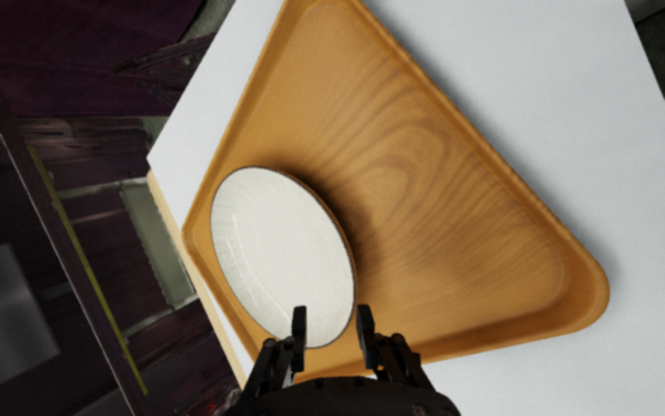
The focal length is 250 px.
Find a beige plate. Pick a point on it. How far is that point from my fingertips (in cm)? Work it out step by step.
Where the fingertips would meet: at (331, 320), depth ≈ 15.9 cm
Beige plate: at (282, 217), depth ≈ 23.9 cm
Ahead = object depth - fingertip depth = 23.9 - 15.9 = 8.0 cm
Right of the fingertips ≈ -4.8 cm
Down from the fingertips ≈ -6.2 cm
Straight-line distance = √(ahead² + right² + down²) = √(8.0² + (-4.8)² + (-6.2)²) = 11.2 cm
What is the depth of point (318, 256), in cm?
22.7
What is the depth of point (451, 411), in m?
0.096
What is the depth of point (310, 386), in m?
0.105
